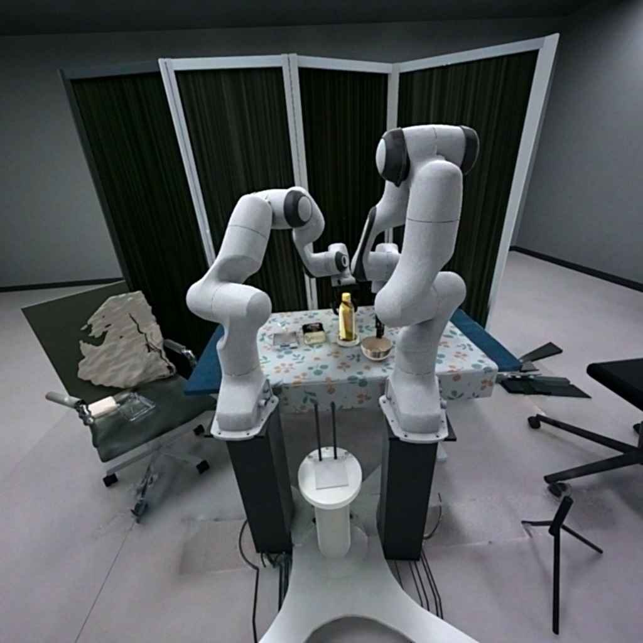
[request] Where along the depth axis is the beige bowl seen at (373, 343), counting from the camera? Measure in millimetres.
[reply] 1161
[request] Which sits closer to the camera, the spot at (465, 152) or the black rectangular tin seen at (313, 335), in this frame?
[reply] spot at (465, 152)
[request] Out of the spot at (112, 341) and the digital scale seen at (280, 338), which one is the farther away?
[reply] spot at (112, 341)
[request] The yellow bottle seen at (348, 329) to the black rectangular tin seen at (313, 335), how far? Measure in millimetres.
[reply] 148
